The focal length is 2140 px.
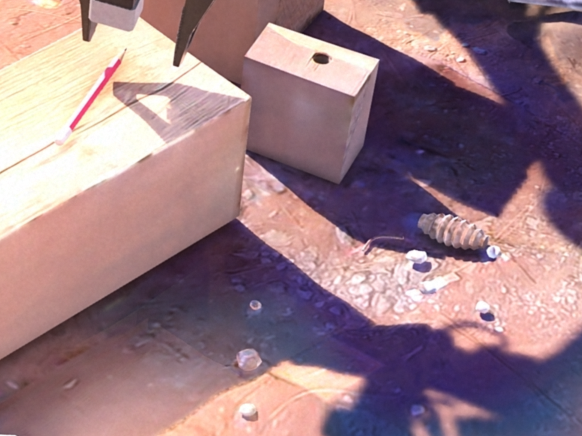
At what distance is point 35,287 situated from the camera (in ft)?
5.054

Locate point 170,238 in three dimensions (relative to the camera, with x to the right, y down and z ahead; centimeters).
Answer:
(-9.2, 1.6, 164.0)

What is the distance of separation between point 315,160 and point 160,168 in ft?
0.640

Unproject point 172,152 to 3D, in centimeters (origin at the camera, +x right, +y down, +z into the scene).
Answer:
(-8.7, -4.8, 157.4)

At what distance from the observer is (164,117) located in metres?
1.586

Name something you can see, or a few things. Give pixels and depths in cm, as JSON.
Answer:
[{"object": "wood block", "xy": [323, 137], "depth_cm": 171.0}, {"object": "ribbed tapered cylinder", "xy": [454, 235], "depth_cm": 168.0}, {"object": "pink pencil", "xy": [116, 61], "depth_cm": 161.5}]

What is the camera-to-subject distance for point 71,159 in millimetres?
1541

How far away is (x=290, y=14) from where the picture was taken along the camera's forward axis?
6.040ft

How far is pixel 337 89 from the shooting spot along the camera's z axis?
1674 mm

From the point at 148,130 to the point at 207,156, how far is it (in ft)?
0.196

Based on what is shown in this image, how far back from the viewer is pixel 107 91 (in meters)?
1.601

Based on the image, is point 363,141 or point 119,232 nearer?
point 119,232

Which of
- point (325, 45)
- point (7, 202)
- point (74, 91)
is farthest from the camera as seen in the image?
point (325, 45)

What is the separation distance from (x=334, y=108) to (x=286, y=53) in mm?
60

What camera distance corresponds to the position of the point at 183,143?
1578 millimetres

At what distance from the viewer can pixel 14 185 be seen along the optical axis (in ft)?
4.971

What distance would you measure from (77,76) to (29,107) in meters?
0.051

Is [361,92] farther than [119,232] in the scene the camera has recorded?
Yes
